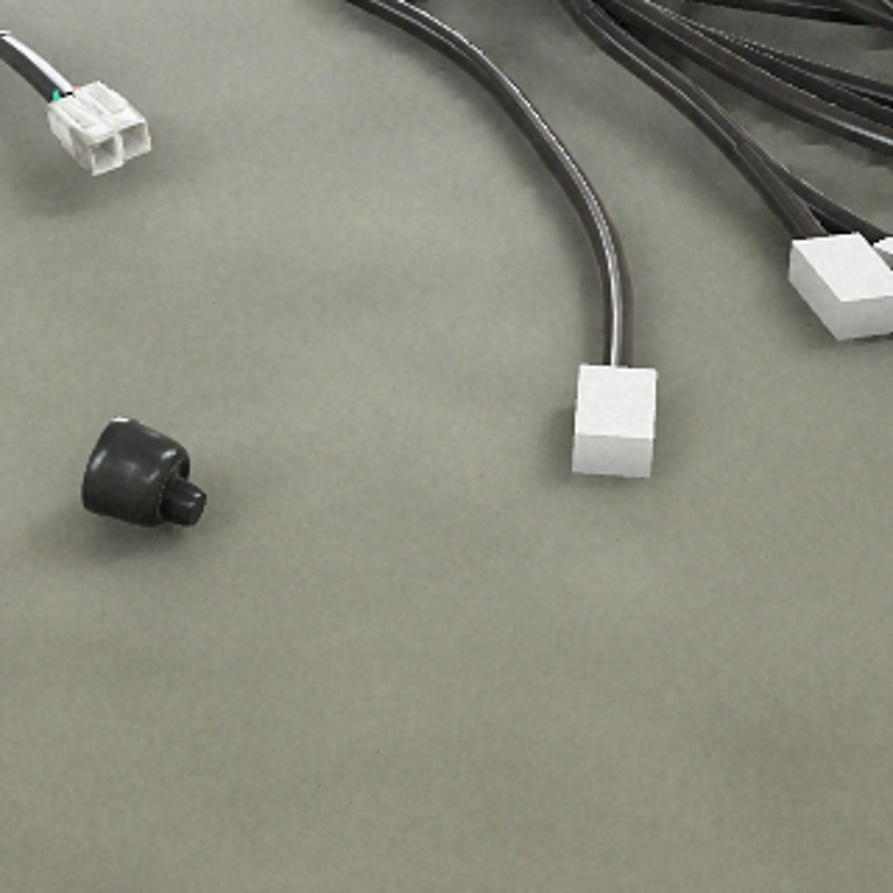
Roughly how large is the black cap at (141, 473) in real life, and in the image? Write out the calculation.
True span ≈ 2.3 cm
Edge pixels: (89, 458), (205, 493)
Span in pixels = √((205 − 89)² + (493 − 458)²) = 121 px
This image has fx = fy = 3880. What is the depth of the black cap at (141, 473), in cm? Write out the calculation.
Distance from the camera = focal length × true span ÷ span in pixels = 3880 × 2.3 ÷ 121 = 73.8 cm
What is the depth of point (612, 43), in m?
0.878
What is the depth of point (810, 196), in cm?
82.4
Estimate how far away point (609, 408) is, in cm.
75.1
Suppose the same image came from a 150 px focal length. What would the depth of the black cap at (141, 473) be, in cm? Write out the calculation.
Distance from the camera = focal length × true span ÷ span in pixels = 150 × 2.3 ÷ 121 = 2.9 cm
